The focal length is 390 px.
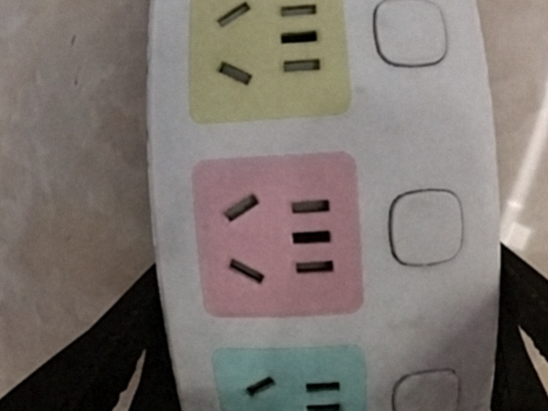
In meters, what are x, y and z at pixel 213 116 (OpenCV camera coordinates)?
(-0.013, -0.018, 0.079)

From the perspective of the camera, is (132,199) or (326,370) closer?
(326,370)

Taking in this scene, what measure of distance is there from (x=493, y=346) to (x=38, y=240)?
6.67 inches

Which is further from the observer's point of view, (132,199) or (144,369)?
(132,199)

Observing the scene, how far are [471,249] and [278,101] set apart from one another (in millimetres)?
52

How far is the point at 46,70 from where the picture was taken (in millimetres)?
141

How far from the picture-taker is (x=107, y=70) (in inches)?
5.40

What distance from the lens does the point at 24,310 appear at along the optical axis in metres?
0.155

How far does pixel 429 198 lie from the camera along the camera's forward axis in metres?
0.075

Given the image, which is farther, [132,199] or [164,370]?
[132,199]

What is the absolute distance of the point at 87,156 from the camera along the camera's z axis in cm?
14.2

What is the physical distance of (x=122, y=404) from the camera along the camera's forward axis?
0.153 m

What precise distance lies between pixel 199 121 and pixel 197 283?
35mm

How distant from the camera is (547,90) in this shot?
0.115 m

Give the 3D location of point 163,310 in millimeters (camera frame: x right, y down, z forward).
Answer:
(-26, 25, 88)

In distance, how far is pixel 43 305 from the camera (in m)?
0.153
